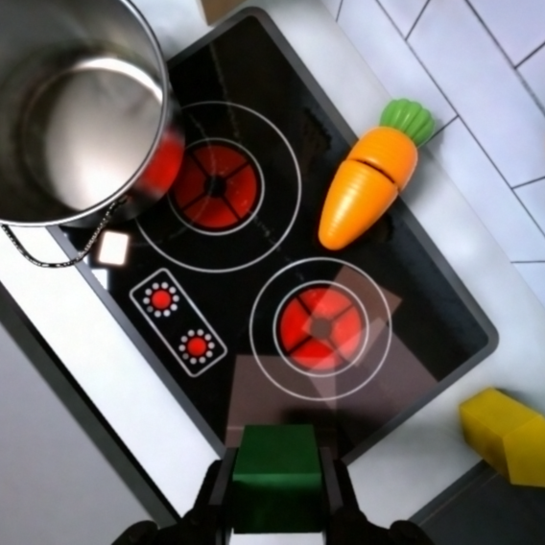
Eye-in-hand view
[INFO] left-right and up-down from the tool axis to the orange carrot at (364, 187): Right: 4.5 cm, up: 14.1 cm.
[INFO] sideways offset of the yellow block at (521, 438) from fingertips: Right: 12.9 cm.
[INFO] tool tip to the orange carrot at (364, 187) along axis: 1.8 cm.
